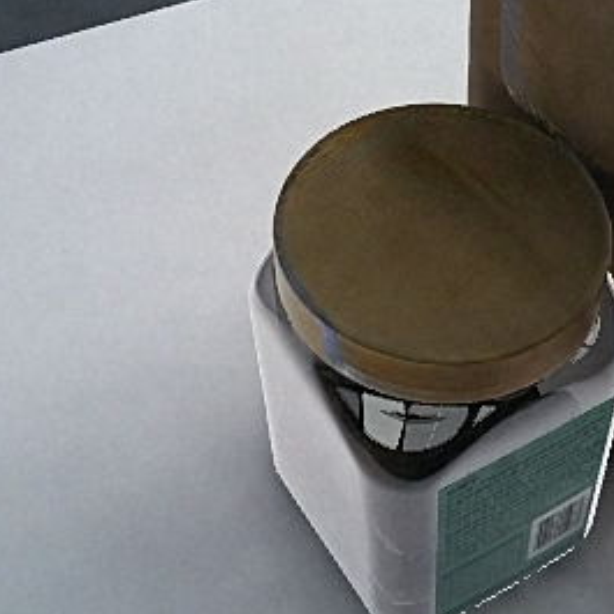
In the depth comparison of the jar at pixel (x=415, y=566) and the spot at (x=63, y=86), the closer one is the jar at pixel (x=415, y=566).
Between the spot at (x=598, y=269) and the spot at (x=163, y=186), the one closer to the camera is the spot at (x=598, y=269).
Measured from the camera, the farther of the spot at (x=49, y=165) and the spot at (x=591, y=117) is the spot at (x=49, y=165).
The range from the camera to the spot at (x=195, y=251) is five hundred thirty-six millimetres.
